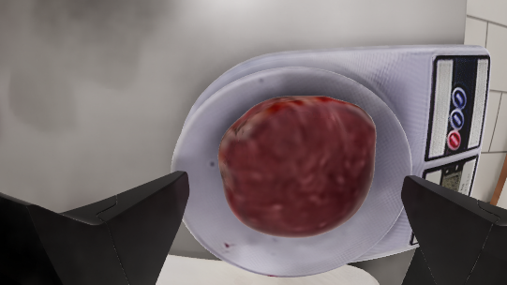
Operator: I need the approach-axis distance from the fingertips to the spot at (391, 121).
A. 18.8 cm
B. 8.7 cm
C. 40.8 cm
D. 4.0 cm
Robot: D
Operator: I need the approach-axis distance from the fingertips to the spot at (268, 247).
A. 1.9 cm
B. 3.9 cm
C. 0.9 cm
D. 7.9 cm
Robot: B
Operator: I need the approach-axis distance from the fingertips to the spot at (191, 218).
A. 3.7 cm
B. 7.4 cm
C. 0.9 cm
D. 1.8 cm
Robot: A
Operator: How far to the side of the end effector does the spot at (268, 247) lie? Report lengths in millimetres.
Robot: 15 mm left
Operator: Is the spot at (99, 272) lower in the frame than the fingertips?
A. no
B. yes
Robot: B
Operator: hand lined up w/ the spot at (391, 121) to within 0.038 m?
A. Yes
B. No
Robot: B
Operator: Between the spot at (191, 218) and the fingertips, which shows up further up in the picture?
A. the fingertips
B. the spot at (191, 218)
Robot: A
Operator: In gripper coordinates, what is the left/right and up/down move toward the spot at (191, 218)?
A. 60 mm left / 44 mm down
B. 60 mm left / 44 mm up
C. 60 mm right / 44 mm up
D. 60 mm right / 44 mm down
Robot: A
